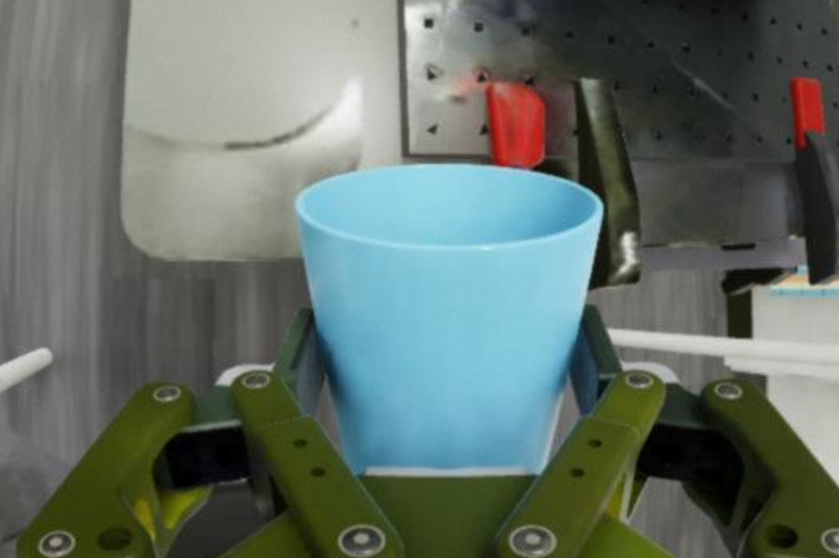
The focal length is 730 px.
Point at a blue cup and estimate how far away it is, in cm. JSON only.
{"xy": [421, 364], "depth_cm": 15.7}
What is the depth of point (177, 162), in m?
0.301
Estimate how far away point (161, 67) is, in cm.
30.3
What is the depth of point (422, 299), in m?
0.151
